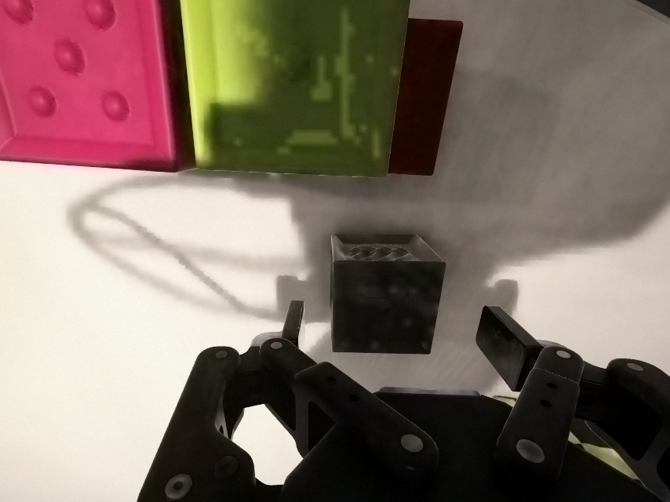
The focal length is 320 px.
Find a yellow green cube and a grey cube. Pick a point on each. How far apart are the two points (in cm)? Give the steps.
Yellow green cube: at (322, 82), depth: about 8.3 cm
Grey cube: at (371, 281), depth: about 16.4 cm
Gap in the image plane: about 5.7 cm
Depth gap = 16.4 - 8.3 = 8.1 cm
Total distance = sqrt(gap in the image plane^2 + depth gap^2) = sqrt(5.7^2 + 8.1^2) = 9.9 cm
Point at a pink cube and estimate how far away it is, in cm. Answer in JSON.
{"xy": [63, 7], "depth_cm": 8.0}
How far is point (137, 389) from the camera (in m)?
0.266
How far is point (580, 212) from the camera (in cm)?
19.2
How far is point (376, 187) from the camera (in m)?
0.192
